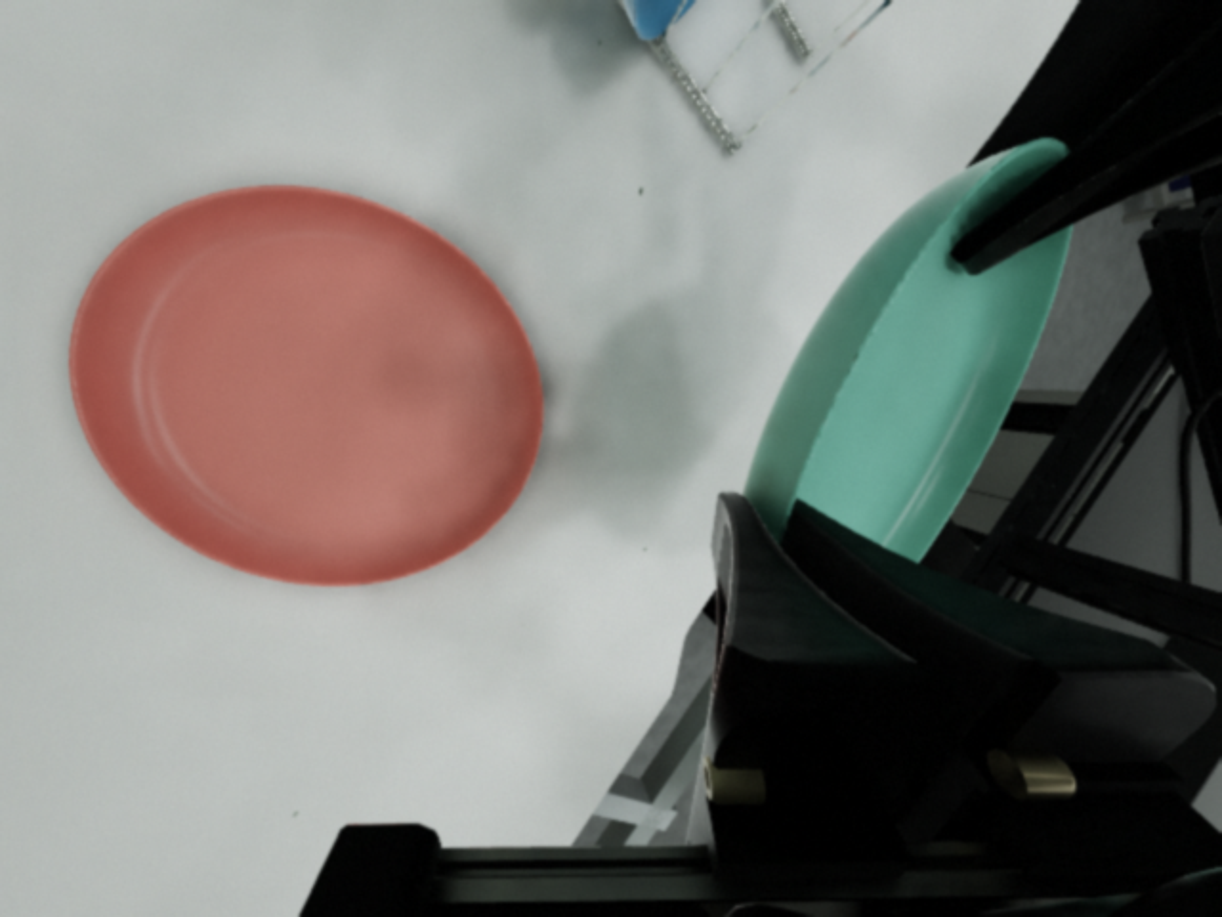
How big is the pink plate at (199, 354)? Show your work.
Real size: about 19.8 cm
Edge pixels: (244, 570), (368, 198)
Size in pixels = sqrt((368 - 244)^2 + (570 - 198)^2) = 392 px
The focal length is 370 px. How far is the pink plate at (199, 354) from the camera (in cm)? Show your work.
Depth = focal length * real size / size in pixels = 370 * 19.8 / 392 = 18.7 cm
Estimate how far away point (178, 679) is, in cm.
21.2
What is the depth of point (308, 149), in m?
0.185
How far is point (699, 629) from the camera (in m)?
1.327
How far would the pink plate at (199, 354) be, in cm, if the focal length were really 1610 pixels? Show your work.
Depth = focal length * real size / size in pixels = 1610 * 19.8 / 392 = 81.3 cm
